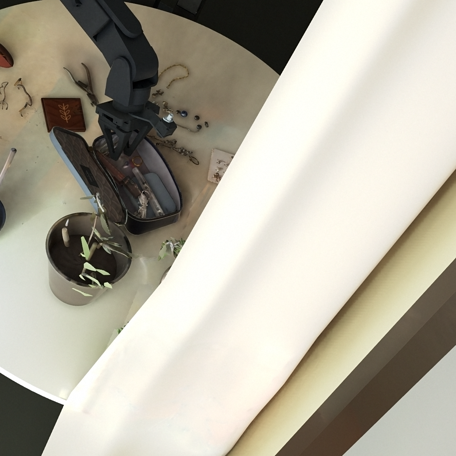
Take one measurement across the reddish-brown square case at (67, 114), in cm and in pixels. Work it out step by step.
True size ≈ 7.4 cm
Edge pixels: (44, 115), (83, 114)
Apparent size = √((83 - 44)² + (115 - 114)²) = 39 px
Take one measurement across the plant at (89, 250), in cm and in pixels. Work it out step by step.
True size ≈ 14.6 cm
Edge pixels: (48, 279), (121, 228)
Apparent size = √((121 - 48)² + (279 - 228)²) = 89 px
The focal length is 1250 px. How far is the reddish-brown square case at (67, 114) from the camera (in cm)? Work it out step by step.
Distance from the camera = focal length × true size / apparent size = 1250 × 7.4 / 39 = 237.2 cm
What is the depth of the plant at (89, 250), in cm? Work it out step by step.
Distance from the camera = focal length × true size / apparent size = 1250 × 14.6 / 89 = 205.1 cm
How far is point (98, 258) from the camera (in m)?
2.094
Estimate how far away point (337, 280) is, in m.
1.604
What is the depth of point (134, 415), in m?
1.964
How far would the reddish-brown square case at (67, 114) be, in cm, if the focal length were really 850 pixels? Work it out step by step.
Distance from the camera = focal length × true size / apparent size = 850 × 7.4 / 39 = 161.3 cm
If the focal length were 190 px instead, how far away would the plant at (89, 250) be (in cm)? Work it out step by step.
Distance from the camera = focal length × true size / apparent size = 190 × 14.6 / 89 = 31.2 cm
